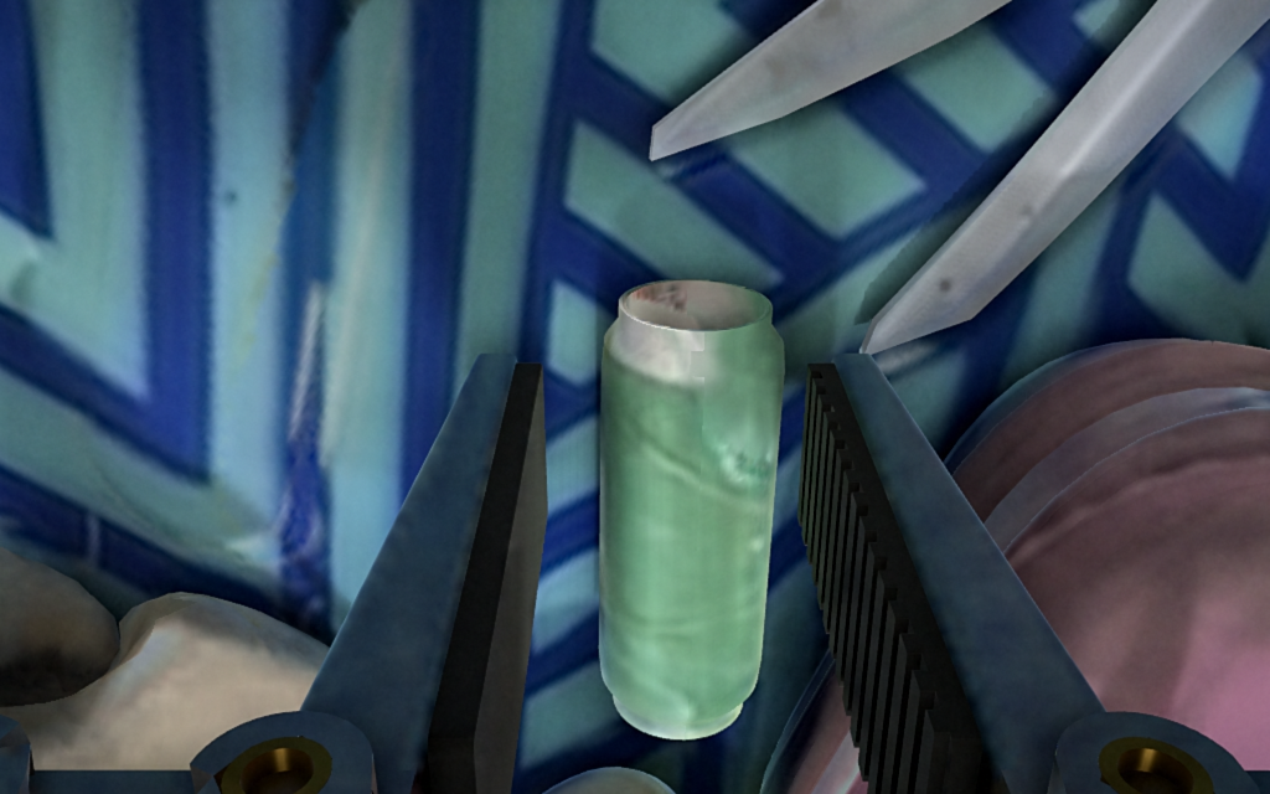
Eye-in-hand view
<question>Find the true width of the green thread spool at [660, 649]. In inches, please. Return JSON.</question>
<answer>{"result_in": 0.8}</answer>
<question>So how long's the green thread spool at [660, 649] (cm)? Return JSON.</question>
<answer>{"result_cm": 5.9}</answer>
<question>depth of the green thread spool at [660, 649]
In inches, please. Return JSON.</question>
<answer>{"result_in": 5.6}</answer>
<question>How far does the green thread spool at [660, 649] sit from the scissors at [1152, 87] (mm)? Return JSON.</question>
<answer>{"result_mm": 88}</answer>
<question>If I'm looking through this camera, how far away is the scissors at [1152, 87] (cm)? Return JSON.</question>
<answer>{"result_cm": 13.5}</answer>
